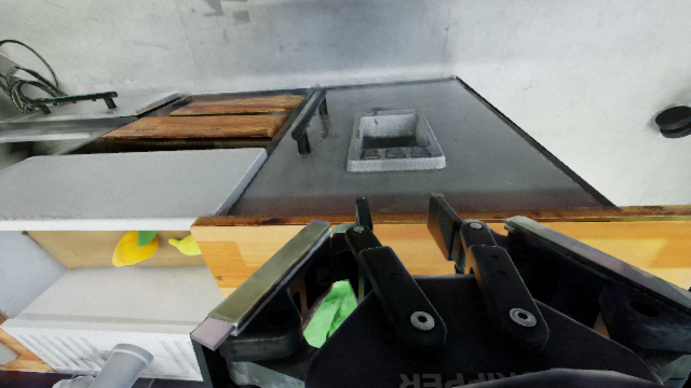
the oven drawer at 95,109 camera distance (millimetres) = 616
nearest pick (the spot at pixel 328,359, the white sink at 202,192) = spot at pixel 328,359
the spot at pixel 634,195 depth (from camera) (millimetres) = 807
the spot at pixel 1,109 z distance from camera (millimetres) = 816
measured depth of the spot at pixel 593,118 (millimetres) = 697
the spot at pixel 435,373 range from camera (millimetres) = 63
